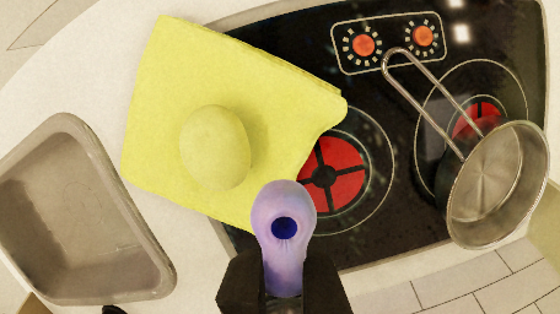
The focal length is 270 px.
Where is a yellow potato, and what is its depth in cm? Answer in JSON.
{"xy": [209, 125], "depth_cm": 11.1}
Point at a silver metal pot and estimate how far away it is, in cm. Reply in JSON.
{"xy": [496, 184], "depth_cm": 17.2}
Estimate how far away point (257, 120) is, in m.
0.140
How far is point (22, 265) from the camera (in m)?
0.215
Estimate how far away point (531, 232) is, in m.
0.200
